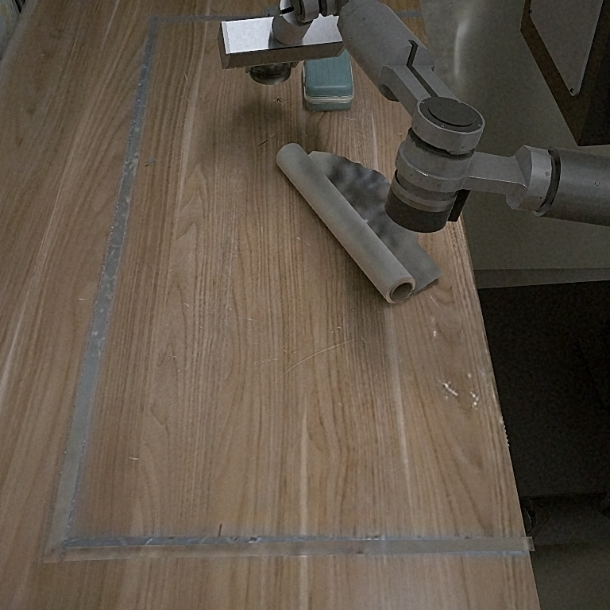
Query: Give the depth of the teal case at [331, 102] relative to the camera. I need it in centimetres.
Result: 130.4 cm.
Query: Is the silver aluminum foil roll at [348, 217] in excess of 200 cm from the lens? True or false?
Result: False.
Query: Give the depth of point [59, 227] relative to the camera. I need it in centimetres.
Result: 114.4 cm.
Query: Roughly how far is the silver aluminum foil roll at [348, 217] from the teal case at [331, 102] in the actual scene (centimetres)?
Result: 29.6 cm.
Query: How far would I have to move to get from point [59, 227] to point [127, 326] in a straight line (centimetres)?
Result: 21.6 cm.
Query: Estimate the distance that separates point [339, 75] and point [466, 257]. I need it in centimetres.
Result: 39.6 cm.
Query: Which sits in front relative to the camera, point [127, 326] or point [580, 237]?
Result: Point [127, 326].
